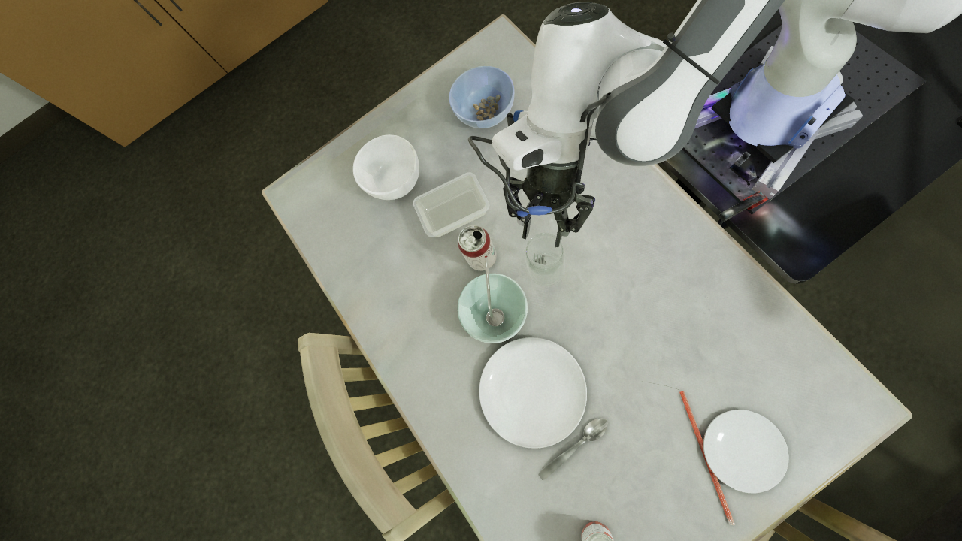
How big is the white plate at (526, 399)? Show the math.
Actual size ≈ 20.7 cm
Opposite edges: (493, 354), (571, 432)
Size in pixels = √((571 − 493)² + (432 − 354)²) = 110 px
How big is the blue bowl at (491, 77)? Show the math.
Actual size ≈ 15.0 cm
Opposite edges: (449, 97), (513, 97)
Size in pixels = 513 − 449 = 64 px
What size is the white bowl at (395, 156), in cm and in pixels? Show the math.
Actual size ≈ 15.0 cm
Opposite edges: (353, 167), (419, 167)
Size in pixels = 419 − 353 = 66 px
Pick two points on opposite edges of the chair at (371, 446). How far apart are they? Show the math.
Actual size ≈ 41.3 cm
Opposite edges: (302, 336), (421, 526)
Size in pixels = √((421 − 302)² + (526 − 336)²) = 224 px
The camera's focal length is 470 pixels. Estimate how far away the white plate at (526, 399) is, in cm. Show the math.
Depth = focal length × actual size ÷ size in pixels = 470 × 20.7 ÷ 110 = 88.4 cm
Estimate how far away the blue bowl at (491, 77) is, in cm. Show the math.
Depth = focal length × actual size ÷ size in pixels = 470 × 15.0 ÷ 64 = 110.2 cm
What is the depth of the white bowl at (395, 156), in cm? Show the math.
Depth = focal length × actual size ÷ size in pixels = 470 × 15.0 ÷ 66 = 106.8 cm
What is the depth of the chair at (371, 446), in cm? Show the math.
Depth = focal length × actual size ÷ size in pixels = 470 × 41.3 ÷ 224 = 86.7 cm
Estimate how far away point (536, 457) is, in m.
0.886
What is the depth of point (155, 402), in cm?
186.9
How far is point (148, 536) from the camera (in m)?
1.722
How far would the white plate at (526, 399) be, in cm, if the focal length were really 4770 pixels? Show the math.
Depth = focal length × actual size ÷ size in pixels = 4770 × 20.7 ÷ 110 = 897.6 cm
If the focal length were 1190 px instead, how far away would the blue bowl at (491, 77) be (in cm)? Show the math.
Depth = focal length × actual size ÷ size in pixels = 1190 × 15.0 ÷ 64 = 278.9 cm
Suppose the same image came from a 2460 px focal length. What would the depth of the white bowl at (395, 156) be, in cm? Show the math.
Depth = focal length × actual size ÷ size in pixels = 2460 × 15.0 ÷ 66 = 559.1 cm
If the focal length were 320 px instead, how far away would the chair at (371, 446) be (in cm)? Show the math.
Depth = focal length × actual size ÷ size in pixels = 320 × 41.3 ÷ 224 = 59.0 cm
